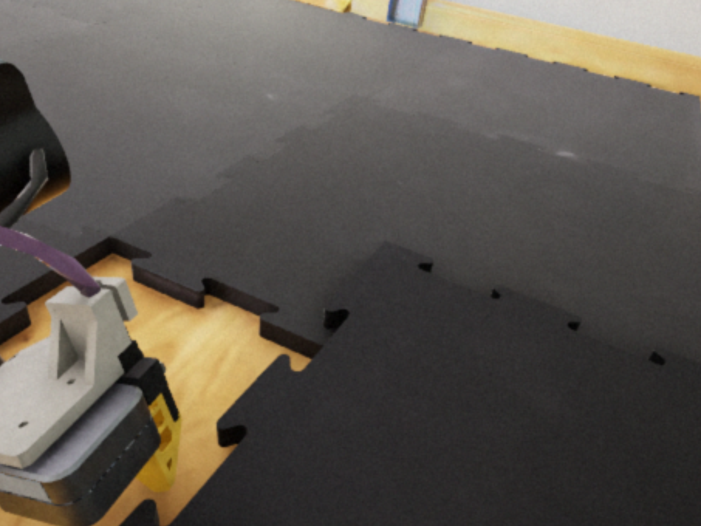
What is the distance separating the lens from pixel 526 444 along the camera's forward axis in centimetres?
32.4

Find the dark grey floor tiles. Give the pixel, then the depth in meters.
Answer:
(556, 118), 0.869 meters

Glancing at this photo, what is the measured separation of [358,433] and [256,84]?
0.63 meters

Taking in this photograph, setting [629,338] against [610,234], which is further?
[610,234]

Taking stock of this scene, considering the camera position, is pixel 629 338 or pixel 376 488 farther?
pixel 629 338

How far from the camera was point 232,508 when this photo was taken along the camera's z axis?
0.903 ft

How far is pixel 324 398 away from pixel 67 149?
419 millimetres

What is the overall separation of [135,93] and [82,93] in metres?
0.06

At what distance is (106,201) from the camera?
0.51 meters

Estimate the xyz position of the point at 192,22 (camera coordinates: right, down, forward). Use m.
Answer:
(-0.289, -0.440, 1.057)

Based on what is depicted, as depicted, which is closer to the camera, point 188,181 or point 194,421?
point 194,421

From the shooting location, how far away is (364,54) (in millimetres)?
1024

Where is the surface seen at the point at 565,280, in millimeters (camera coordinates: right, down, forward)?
(189, 16, 502)

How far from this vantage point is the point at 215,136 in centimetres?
65.6

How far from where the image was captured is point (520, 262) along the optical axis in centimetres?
51.8

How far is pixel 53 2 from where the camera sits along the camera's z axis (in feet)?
3.44

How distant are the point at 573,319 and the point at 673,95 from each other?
2.796 ft

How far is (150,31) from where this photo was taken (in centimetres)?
97.3
